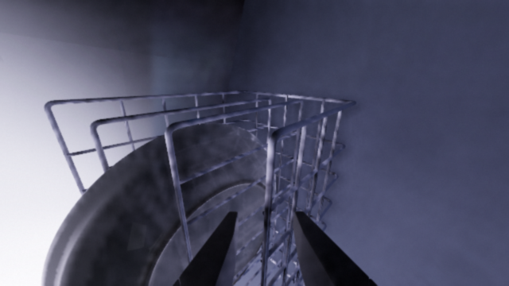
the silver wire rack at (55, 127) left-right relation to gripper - left
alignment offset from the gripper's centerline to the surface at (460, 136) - 10.8 cm right, then 3.4 cm up
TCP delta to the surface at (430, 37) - 9.0 cm right, then 8.5 cm up, then 4.3 cm forward
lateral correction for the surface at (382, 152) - right
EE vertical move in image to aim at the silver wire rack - up
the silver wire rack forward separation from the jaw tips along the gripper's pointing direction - 3.7 cm
